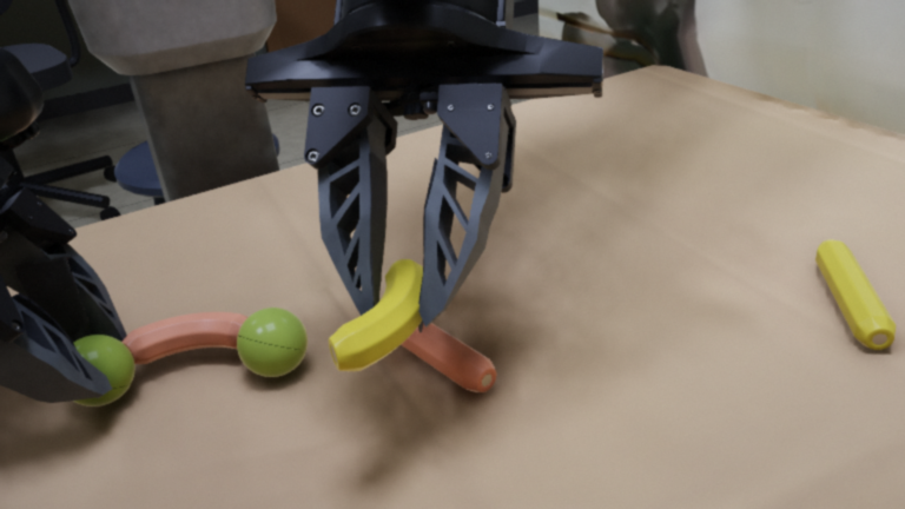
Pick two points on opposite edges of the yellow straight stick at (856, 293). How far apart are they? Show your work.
Physical span ≈ 1.9 cm
Edge pixels: (838, 305), (871, 284)
Apparent span = sqrt((871 - 838)^2 + (305 - 284)^2) = 39 px
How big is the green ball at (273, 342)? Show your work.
Physical span ≈ 3.3 cm
Edge pixels: (237, 342), (307, 342)
Apparent span = 307 - 237 = 70 px
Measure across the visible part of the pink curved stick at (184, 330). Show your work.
Physical span ≈ 1.8 cm
Edge pixels: (182, 315), (188, 349)
Apparent span = sqrt((188 - 182)^2 + (349 - 315)^2) = 35 px
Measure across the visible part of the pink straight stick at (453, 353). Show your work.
Physical span ≈ 1.8 cm
Edge pixels: (441, 372), (462, 341)
Apparent span = sqrt((462 - 441)^2 + (372 - 341)^2) = 37 px
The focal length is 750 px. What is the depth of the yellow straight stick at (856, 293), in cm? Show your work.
Distance from the camera = focal length * physical span / apparent span = 750 * 1.9 / 39 = 36.5 cm
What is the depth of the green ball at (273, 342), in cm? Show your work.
Distance from the camera = focal length * physical span / apparent span = 750 * 3.3 / 70 = 35.4 cm
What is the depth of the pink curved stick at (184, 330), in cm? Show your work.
Distance from the camera = focal length * physical span / apparent span = 750 * 1.8 / 35 = 38.6 cm
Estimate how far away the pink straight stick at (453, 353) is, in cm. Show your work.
Distance from the camera = focal length * physical span / apparent span = 750 * 1.8 / 37 = 36.5 cm
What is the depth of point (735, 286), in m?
0.411
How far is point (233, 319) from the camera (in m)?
0.378
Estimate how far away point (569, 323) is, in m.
0.394
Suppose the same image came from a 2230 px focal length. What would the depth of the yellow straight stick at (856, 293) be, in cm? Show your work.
Distance from the camera = focal length * physical span / apparent span = 2230 * 1.9 / 39 = 108.6 cm
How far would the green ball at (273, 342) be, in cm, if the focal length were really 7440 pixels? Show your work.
Distance from the camera = focal length * physical span / apparent span = 7440 * 3.3 / 70 = 350.7 cm
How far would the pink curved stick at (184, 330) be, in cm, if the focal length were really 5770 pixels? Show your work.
Distance from the camera = focal length * physical span / apparent span = 5770 * 1.8 / 35 = 296.7 cm
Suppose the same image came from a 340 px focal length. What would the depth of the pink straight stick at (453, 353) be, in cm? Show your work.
Distance from the camera = focal length * physical span / apparent span = 340 * 1.8 / 37 = 16.5 cm
